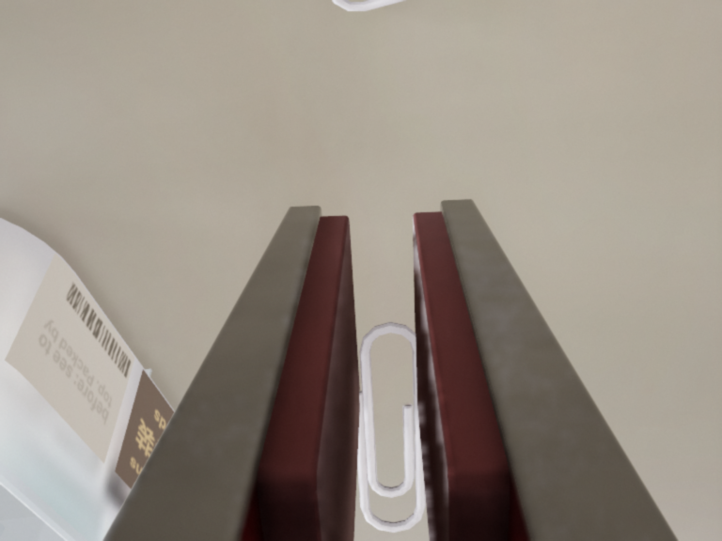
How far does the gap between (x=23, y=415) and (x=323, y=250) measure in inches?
2.32

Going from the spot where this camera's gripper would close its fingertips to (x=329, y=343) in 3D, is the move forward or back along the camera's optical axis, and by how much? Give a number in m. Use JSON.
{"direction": "back", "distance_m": 0.030}

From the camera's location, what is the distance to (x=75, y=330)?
0.110m

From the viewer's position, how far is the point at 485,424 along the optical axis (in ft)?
0.122

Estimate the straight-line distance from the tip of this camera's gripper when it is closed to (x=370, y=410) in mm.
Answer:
12

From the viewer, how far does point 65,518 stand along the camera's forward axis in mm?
100

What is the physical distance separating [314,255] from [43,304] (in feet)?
0.202

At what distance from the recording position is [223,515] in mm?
31

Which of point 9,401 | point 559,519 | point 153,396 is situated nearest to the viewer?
point 559,519

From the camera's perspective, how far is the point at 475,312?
48 mm

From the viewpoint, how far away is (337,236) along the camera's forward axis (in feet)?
0.215

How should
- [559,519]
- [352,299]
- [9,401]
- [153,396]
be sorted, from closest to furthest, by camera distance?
[559,519] → [352,299] → [9,401] → [153,396]

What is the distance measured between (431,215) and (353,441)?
0.024 metres

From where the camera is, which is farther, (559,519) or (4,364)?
(4,364)

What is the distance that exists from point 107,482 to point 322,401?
0.284 feet

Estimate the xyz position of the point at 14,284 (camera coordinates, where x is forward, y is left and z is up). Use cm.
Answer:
(10.2, 5.2, -0.2)

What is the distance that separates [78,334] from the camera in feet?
0.364

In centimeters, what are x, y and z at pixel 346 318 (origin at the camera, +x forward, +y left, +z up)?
(6.2, 0.1, -0.4)

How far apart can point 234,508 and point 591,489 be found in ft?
0.054

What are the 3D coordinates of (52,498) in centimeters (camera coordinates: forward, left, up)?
(9.8, 4.4, -3.3)

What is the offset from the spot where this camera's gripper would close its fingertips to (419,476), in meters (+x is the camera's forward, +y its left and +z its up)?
(0.006, -0.004, -0.021)

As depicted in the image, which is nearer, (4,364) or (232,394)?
(232,394)

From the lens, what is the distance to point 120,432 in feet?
0.392

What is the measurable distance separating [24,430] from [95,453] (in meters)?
0.017

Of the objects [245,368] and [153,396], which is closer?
[245,368]

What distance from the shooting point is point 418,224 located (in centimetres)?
6.7
